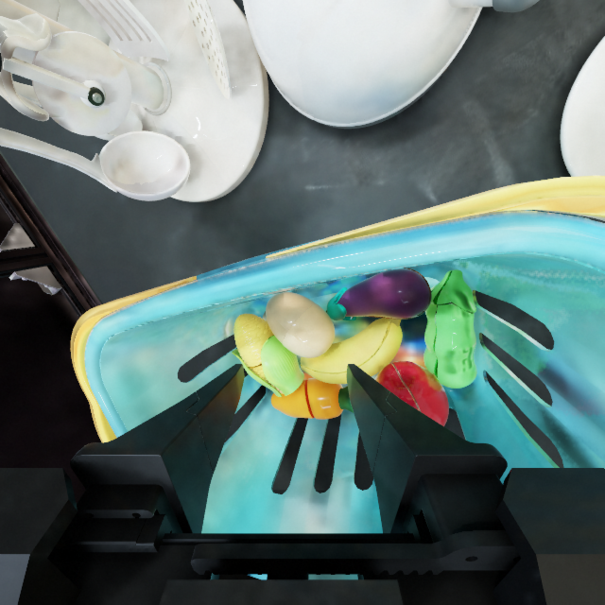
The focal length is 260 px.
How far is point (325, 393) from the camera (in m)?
0.215
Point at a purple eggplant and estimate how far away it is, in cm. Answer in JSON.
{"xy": [353, 302], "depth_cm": 18.4}
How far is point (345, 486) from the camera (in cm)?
18.2
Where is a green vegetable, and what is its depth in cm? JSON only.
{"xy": [454, 354], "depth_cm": 16.4}
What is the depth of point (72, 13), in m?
0.175
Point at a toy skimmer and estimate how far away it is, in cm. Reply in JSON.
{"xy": [218, 61], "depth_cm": 16.1}
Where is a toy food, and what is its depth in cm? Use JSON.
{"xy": [317, 339], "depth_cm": 18.8}
